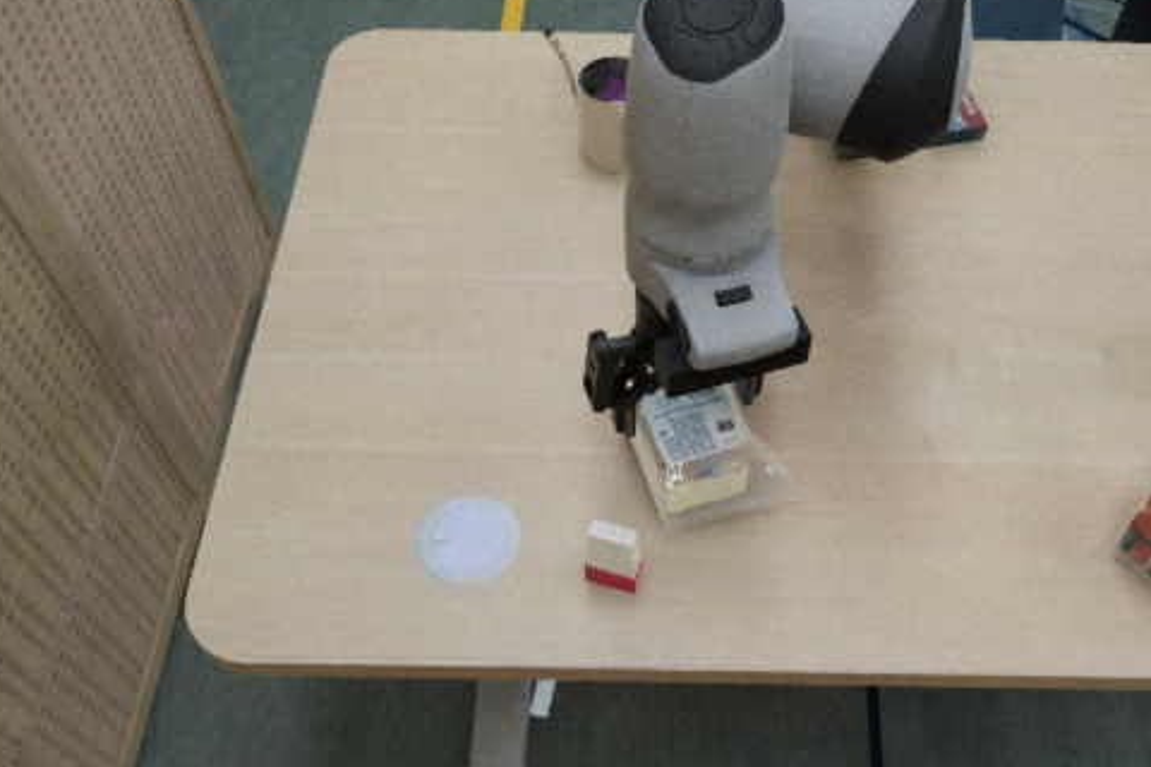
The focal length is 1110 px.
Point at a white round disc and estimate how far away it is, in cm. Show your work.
Position in the image: (473, 535)
Opposite edges: (414, 541), (519, 541)
Apparent span = 519 - 414 = 105 px
Actual span: about 7.7 cm
Distance = focal length * actual span / apparent span = 1110 * 7.7 / 105 = 81.4 cm
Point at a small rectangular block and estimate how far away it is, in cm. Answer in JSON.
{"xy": [619, 571], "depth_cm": 78.3}
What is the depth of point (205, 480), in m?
1.64
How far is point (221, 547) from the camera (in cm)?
82.0
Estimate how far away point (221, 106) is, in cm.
166.2
